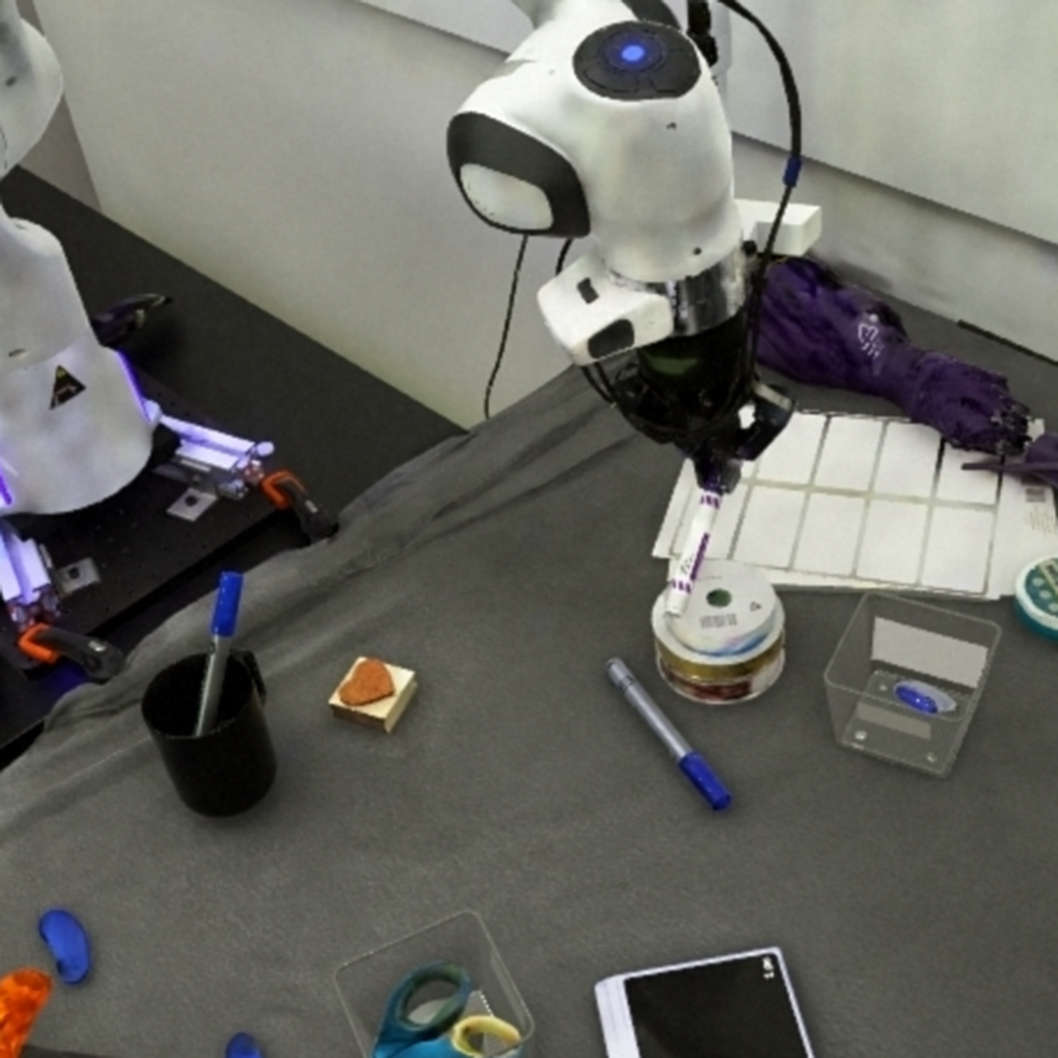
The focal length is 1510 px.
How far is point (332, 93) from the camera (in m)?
2.124
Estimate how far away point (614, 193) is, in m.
0.859
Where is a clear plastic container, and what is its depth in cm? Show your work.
Pixel: (913, 654)
Edge pixels: (878, 759), (929, 604)
Size in pixels = √((929 − 878)² + (759 − 604)²) = 163 px
Actual size ≈ 11.8 cm
Depth = focal length × actual size / size in pixels = 1510 × 11.8 / 163 = 109.3 cm
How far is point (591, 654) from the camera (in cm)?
120.4
